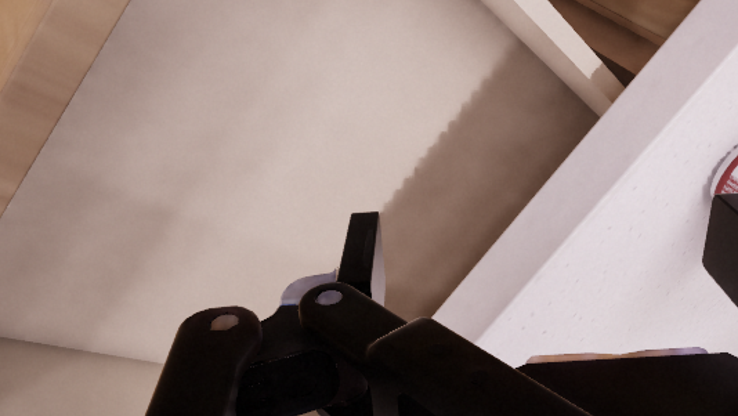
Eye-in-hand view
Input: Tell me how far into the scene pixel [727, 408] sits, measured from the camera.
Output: Estimated at 0.083 m.
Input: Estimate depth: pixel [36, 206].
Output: I'd estimate 0.379 m.
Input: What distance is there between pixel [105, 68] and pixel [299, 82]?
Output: Around 0.107 m, point to point.
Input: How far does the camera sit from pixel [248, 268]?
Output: 0.467 m from the camera.
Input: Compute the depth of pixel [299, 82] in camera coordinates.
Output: The camera is 0.399 m from pixel [299, 82].
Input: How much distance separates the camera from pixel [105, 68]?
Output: The camera is 0.351 m from pixel [105, 68].
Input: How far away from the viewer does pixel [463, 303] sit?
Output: Somewhere near 0.364 m.
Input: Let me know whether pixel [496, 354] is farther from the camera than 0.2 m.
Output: Yes
